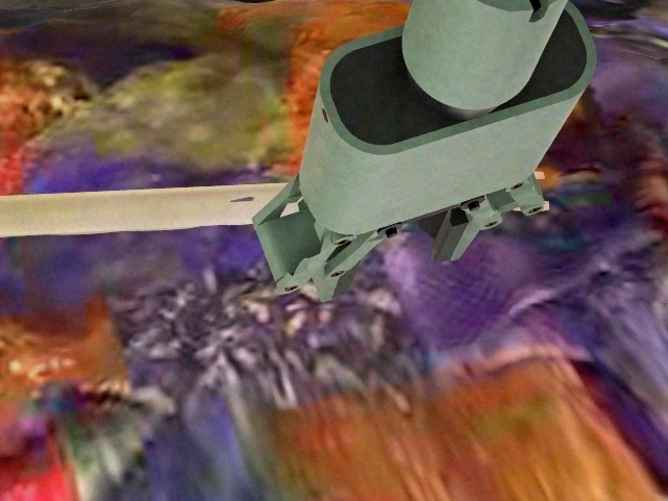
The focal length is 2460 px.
Prompt: Find the distance between the surface at (126, 29) and the camera. I need it in centimeters. Leave out the unit.
Response: 116.9

Prompt: If I'm looking through this camera, how far away is the light wooden ruler located at (81, 214)? I need it in centimeters. Leave out the unit.
Response: 110.2

Prompt: Do you think the surface at (104, 445) or the surface at (372, 139) is closer to the camera?
Response: surface at (372, 139)

Prompt: What's the depth to the surface at (595, 380)? I need it in centimeters. Leave out the unit.
Response: 107.9

Prompt: Distance of the surface at (260, 132) from the lens? I need it in centimeters. Leave out the unit.
Response: 112.4

Prompt: Estimate depth: the surface at (223, 286). I need it in centimeters. Leave out the unit.
Response: 108.4

Prompt: Estimate the camera's range to the surface at (596, 492). I need it in centimeters. Leave out the unit.
Response: 108.6

